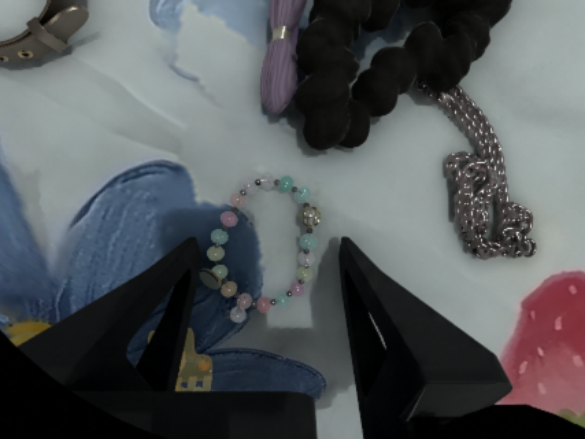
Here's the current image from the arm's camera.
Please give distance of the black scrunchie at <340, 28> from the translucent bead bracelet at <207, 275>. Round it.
5 in
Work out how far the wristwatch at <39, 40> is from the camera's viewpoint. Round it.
4 in
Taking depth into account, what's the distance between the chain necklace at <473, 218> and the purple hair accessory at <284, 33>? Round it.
5 in
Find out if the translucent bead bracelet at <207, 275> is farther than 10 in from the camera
no
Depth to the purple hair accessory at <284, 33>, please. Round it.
4 in
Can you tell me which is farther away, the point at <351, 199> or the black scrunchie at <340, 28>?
the point at <351, 199>
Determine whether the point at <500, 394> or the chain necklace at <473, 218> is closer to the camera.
the point at <500, 394>
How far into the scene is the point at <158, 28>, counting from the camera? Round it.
5 in
